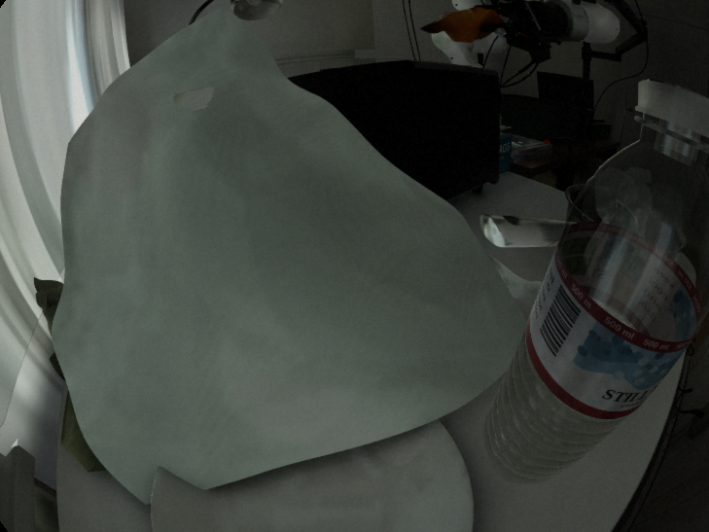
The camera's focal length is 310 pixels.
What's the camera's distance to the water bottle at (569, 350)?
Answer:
From the viewpoint of this photo, the water bottle at (569, 350) is 77 millimetres away.
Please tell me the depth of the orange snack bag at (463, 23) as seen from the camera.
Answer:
The photo places the orange snack bag at (463, 23) at a depth of 353 millimetres.
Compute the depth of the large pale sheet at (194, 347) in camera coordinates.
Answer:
The camera sees the large pale sheet at (194, 347) at a depth of 131 millimetres.
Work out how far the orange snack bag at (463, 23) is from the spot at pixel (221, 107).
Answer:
Between the orange snack bag at (463, 23) and the spot at pixel (221, 107), the distance is 439 millimetres.
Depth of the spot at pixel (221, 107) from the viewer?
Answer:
The spot at pixel (221, 107) is at a depth of 138 millimetres.
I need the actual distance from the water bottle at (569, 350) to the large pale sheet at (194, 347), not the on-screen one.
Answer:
The water bottle at (569, 350) and the large pale sheet at (194, 347) are 156 millimetres apart.
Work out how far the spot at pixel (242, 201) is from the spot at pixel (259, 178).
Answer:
Straight-line distance, the spot at pixel (242, 201) to the spot at pixel (259, 178): 16 millimetres.
